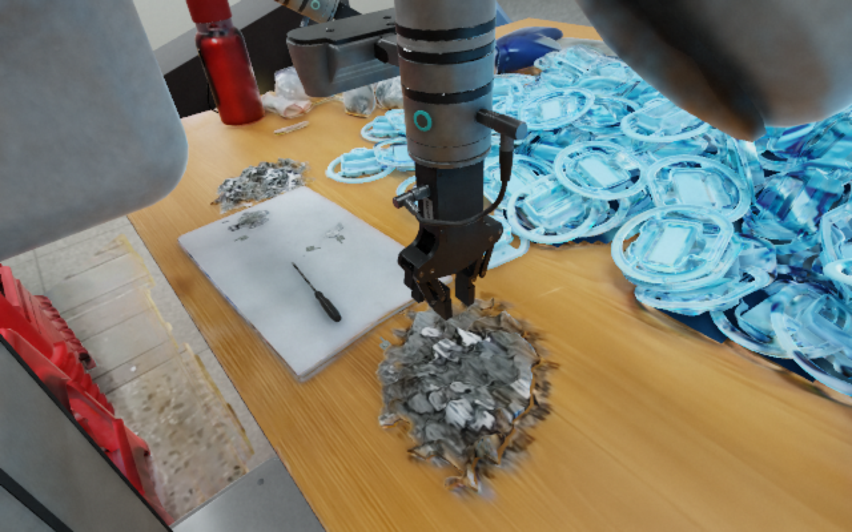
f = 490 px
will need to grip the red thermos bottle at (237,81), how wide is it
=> about 8.3 centimeters
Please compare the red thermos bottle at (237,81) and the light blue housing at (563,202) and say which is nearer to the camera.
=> the light blue housing
